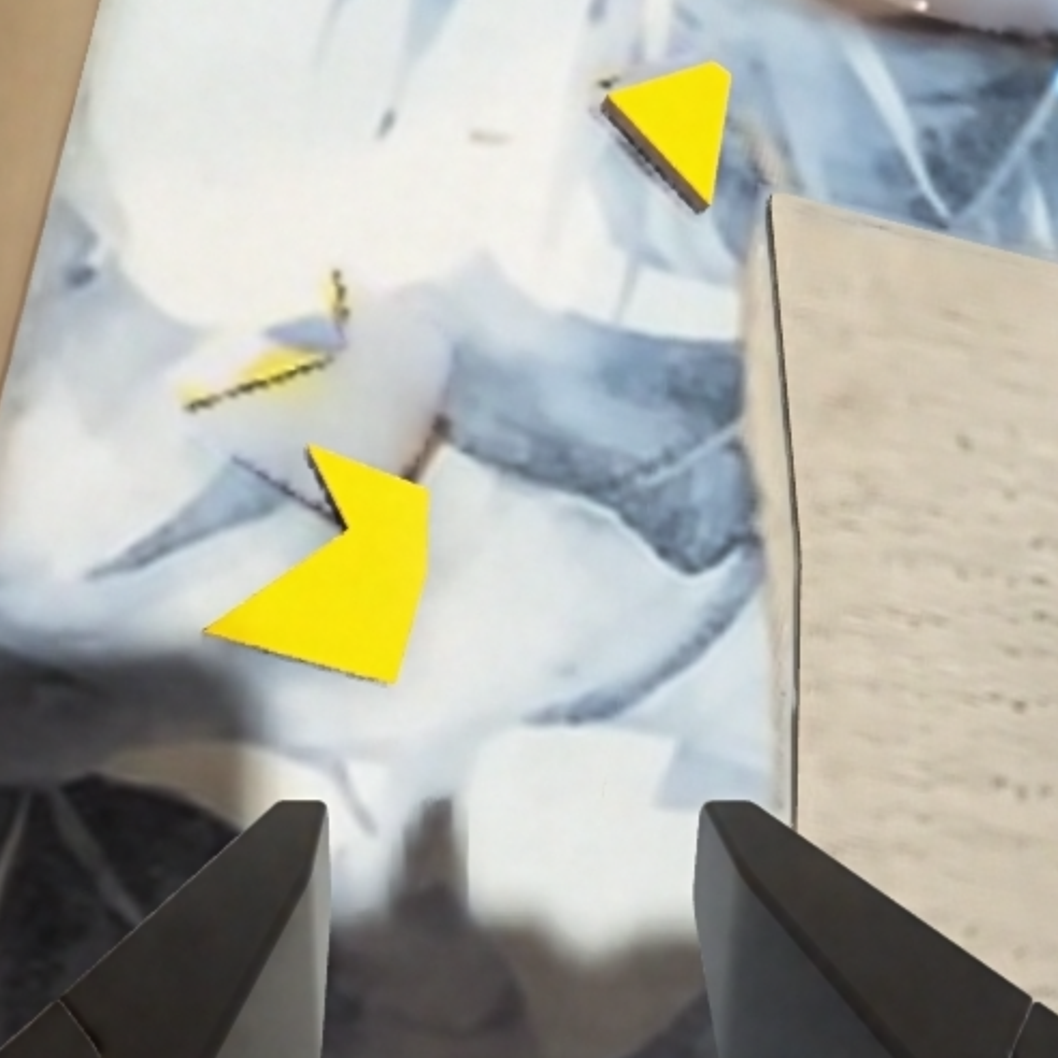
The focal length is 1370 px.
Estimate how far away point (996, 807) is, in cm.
20.0
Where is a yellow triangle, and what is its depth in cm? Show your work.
Pixel: (665, 106)
Edge pixels: (651, 157), (730, 83)
Apparent size = sqrt((730 - 651)**2 + (157 - 83)**2) = 108 px
Real size ~ 1.6 cm
Distance = focal length * real size / apparent size = 1370 * 1.6 / 108 = 20.3 cm
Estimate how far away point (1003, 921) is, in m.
0.20
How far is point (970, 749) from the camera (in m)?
0.20
